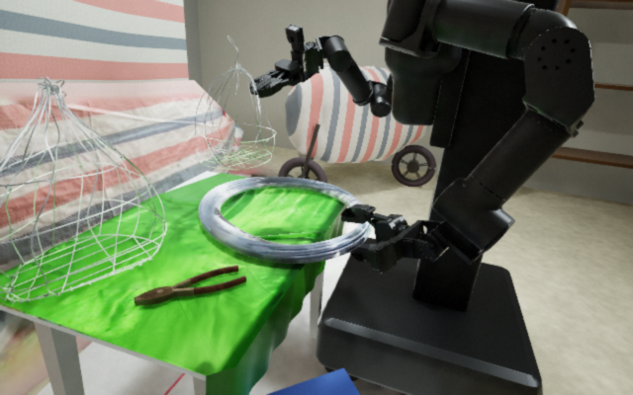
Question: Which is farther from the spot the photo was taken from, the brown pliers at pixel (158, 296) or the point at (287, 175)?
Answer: I think the point at (287, 175).

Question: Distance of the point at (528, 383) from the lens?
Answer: The camera is 857mm from the point at (528, 383).

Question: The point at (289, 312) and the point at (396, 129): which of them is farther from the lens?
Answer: The point at (396, 129) lies farther out.

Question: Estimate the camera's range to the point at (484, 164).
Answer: It's about 579mm away.

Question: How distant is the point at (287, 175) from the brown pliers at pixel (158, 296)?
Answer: The distance is about 1687mm.

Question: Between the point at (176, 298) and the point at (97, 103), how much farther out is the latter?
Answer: I'd say 488mm.

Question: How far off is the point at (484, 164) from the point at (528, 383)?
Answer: About 630mm, straight-line.

